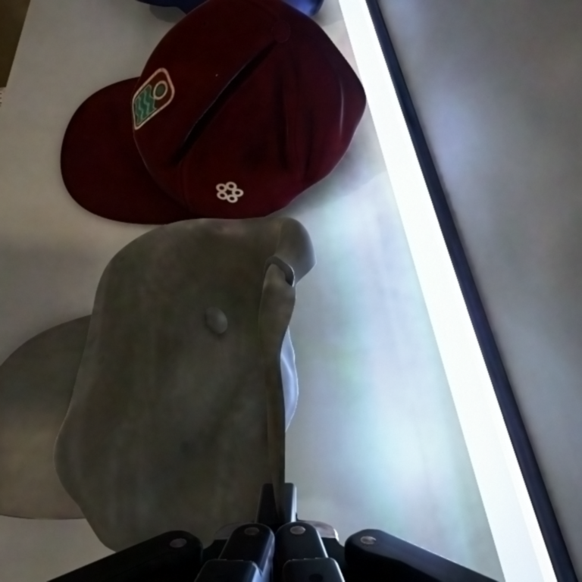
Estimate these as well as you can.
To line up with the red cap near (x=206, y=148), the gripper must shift left.
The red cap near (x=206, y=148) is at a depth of 361 mm.
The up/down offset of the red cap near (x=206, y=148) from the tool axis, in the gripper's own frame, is 216 mm up.
